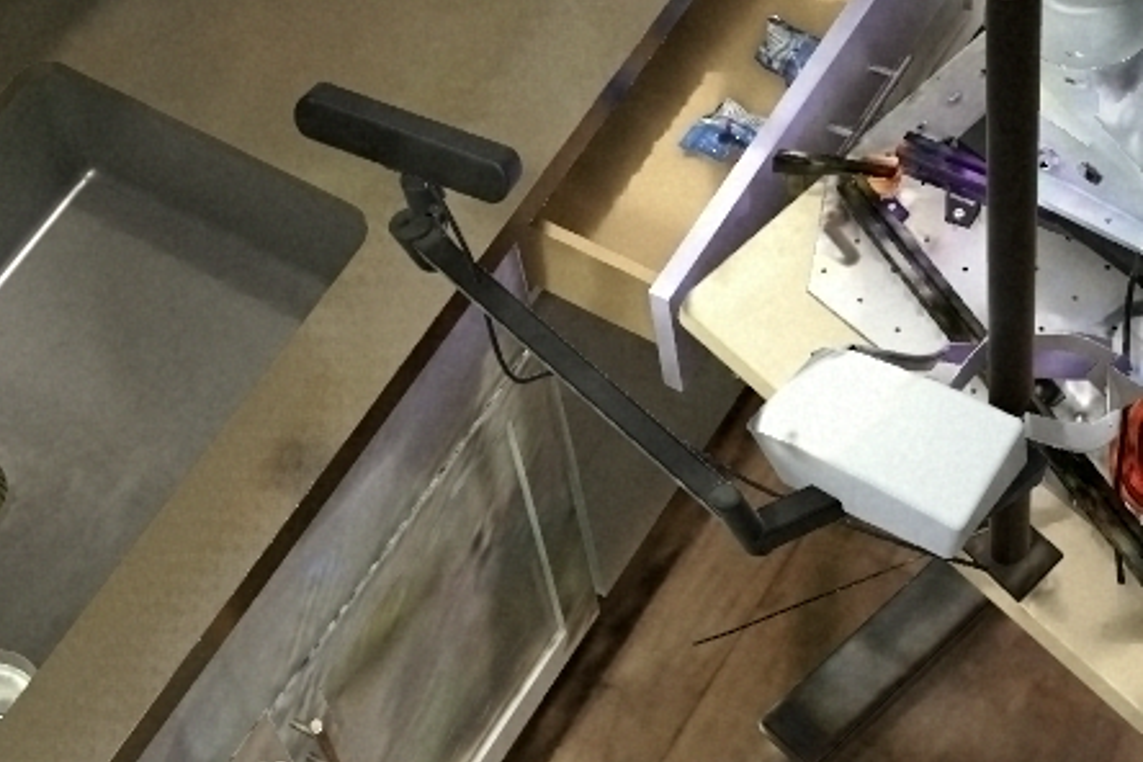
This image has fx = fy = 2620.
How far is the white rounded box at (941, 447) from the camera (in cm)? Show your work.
Real size ≈ 24.2 cm
Edge pixels: (767, 457), (1114, 438)
Apparent size = sqrt((1114 - 767)^2 + (457 - 438)^2) = 348 px
Distance = focal length * real size / apparent size = 2620 * 24.2 / 348 = 182.2 cm
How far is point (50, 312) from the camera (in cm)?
242.2
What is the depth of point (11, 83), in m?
2.346
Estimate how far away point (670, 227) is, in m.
2.357
